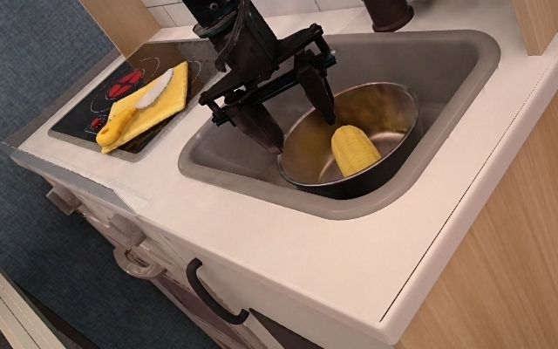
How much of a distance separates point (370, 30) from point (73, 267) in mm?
673

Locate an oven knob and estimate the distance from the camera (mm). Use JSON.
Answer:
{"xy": [71, 202], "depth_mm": 706}

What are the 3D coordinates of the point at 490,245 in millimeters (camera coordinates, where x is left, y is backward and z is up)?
(-129, -337, -43)

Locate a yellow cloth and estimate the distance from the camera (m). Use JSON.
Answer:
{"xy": [174, 93], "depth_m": 0.586}

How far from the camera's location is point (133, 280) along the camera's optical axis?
3.289ft

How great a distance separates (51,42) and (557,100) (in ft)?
2.420

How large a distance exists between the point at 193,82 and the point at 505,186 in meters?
0.362

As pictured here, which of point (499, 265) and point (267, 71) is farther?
point (267, 71)

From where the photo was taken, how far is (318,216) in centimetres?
34.3

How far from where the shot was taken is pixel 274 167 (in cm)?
52.7

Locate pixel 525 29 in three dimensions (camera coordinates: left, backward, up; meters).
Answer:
(-0.150, -0.338, 0.088)

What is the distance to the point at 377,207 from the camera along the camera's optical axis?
12.57 inches

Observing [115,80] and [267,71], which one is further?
[115,80]

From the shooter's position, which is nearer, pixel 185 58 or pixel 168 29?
pixel 185 58

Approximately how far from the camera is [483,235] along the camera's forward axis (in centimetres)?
33.0

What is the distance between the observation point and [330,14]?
0.553m

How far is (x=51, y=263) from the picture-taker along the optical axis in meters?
0.902

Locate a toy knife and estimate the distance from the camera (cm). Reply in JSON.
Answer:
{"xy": [119, 126], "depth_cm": 57.3}

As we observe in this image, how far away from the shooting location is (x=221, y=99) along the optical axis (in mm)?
540

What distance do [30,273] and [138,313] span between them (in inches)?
8.52
